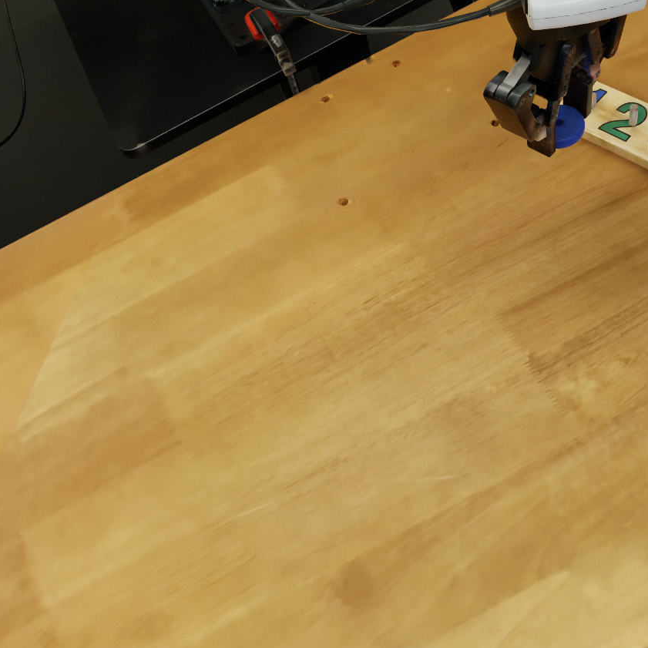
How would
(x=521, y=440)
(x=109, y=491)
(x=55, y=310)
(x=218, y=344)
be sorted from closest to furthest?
(x=521, y=440)
(x=109, y=491)
(x=218, y=344)
(x=55, y=310)

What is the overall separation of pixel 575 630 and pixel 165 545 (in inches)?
12.13

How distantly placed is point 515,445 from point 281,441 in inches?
7.21

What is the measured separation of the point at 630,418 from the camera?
2.125 feet

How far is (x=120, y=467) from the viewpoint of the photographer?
72.2 centimetres

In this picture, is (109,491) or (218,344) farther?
(218,344)

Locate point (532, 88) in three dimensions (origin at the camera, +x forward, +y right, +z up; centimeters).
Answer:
(58.1, 13.9, 15.6)

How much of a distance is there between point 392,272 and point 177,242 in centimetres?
21.3

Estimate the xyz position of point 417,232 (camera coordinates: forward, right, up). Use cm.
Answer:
(77.1, 8.2, 8.1)

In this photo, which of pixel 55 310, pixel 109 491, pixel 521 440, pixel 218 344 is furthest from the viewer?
pixel 55 310

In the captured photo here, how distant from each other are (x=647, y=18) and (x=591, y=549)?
514 mm

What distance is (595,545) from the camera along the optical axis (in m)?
0.610

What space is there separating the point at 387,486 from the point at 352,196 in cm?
28.2

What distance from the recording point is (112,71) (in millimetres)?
962

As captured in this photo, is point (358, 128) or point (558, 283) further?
point (358, 128)

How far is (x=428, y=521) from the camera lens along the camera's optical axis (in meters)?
0.644

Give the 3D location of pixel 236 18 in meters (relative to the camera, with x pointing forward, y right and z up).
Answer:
(0.940, -0.094, 0.330)

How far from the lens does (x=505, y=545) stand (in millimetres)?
623

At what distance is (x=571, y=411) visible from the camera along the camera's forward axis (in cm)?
66.0

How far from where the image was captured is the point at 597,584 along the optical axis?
23.51 inches

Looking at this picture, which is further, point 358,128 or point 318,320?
point 358,128

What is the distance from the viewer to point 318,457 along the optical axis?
2.256ft

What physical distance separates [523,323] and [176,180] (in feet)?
1.226
